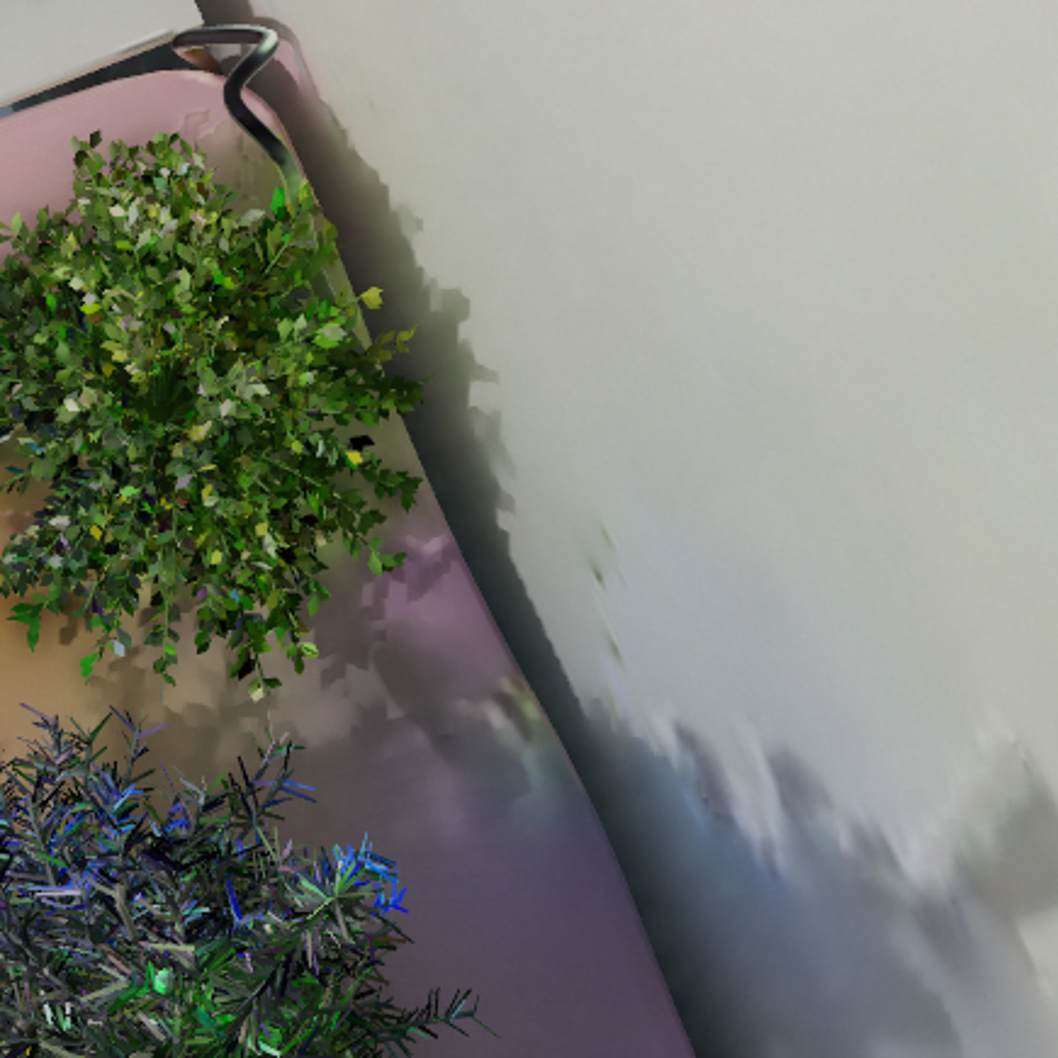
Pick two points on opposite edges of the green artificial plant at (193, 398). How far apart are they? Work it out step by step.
Real size ≈ 24.1 cm
Edge pixels: (4, 598), (338, 245)
Apparent size = √((338 − 4)² + (598 − 245)²) = 486 px
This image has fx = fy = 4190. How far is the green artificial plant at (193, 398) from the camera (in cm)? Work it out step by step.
Distance = focal length × real size ÷ apparent size = 4190 × 24.1 ÷ 486 = 207.8 cm
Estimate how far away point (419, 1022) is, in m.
1.965
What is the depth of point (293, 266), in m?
2.019
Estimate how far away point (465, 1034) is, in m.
1.966
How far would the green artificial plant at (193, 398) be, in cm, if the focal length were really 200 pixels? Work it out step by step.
Distance = focal length × real size ÷ apparent size = 200 × 24.1 ÷ 486 = 9.9 cm
